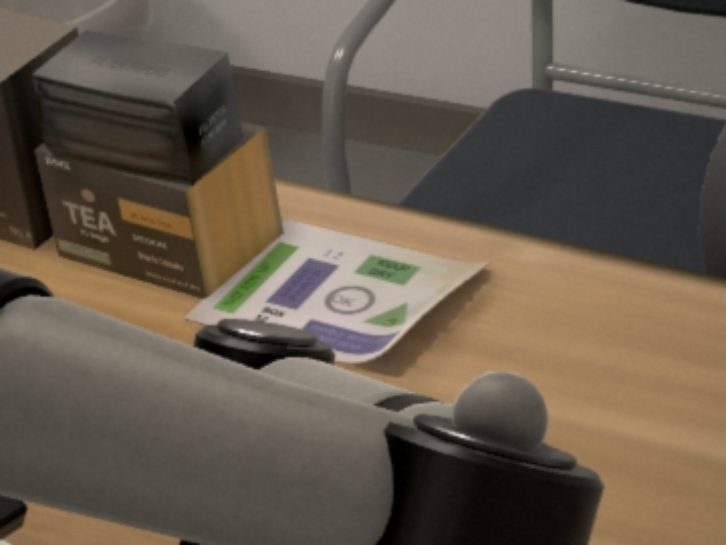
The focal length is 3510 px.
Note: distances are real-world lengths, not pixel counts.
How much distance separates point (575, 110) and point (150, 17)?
0.691 metres

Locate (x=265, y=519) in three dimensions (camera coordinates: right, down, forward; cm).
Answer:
(-3.6, 9.1, 130.1)

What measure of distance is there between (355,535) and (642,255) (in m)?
1.998

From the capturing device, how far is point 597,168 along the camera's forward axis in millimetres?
3410

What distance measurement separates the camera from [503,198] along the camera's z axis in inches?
133.39

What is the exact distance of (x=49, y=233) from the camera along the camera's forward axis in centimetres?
265.3

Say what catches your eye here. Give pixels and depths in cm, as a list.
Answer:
- colored paper leaflet (384,283): 253.6 cm
- black box (166,87): 248.7 cm
- dark tea box (128,212): 255.4 cm

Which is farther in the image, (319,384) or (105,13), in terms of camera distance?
(105,13)

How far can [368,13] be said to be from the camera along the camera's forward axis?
10.893ft

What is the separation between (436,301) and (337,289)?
0.317 feet

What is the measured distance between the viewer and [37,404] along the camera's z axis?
1.318 meters

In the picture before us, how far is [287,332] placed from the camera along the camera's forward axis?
1.583 metres

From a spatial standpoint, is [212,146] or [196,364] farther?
[212,146]

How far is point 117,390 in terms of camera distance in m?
1.314

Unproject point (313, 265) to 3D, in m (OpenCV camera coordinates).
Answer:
(-0.036, -0.005, 2.569)

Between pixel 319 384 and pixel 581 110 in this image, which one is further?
pixel 581 110

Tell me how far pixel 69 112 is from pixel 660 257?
886 millimetres

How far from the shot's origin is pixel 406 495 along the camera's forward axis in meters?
1.286
